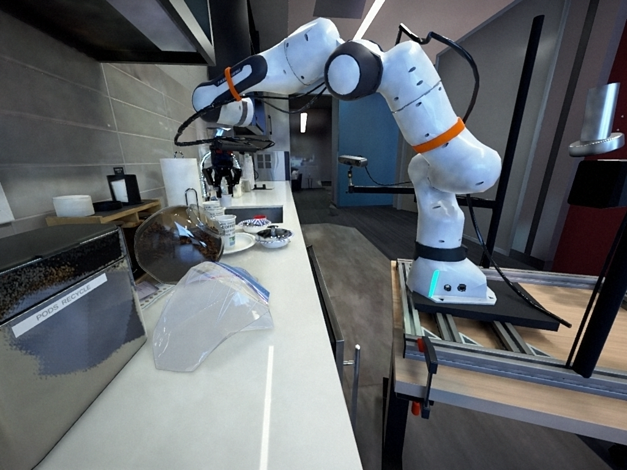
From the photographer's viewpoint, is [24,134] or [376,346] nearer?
[24,134]

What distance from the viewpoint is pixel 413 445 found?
1.041m

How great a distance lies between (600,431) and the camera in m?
0.391

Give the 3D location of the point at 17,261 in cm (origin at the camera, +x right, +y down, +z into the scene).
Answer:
(-30.9, 2.7, 25.4)

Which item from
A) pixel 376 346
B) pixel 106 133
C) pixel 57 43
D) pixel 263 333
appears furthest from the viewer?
pixel 376 346

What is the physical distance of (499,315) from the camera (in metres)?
0.575

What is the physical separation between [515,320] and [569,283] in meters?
0.434

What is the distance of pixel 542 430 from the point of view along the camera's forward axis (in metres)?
1.091

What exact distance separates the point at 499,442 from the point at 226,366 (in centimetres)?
133.9

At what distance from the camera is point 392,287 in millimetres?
810

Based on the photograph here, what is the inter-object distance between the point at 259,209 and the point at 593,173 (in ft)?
5.791

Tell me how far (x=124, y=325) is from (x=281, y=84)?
1.983 ft

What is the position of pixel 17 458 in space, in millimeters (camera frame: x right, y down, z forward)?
(-302, 227, 248)

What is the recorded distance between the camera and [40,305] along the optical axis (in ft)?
0.874

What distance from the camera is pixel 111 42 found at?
0.676 metres

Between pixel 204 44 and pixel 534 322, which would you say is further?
pixel 204 44

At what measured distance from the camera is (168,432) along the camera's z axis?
0.964 ft

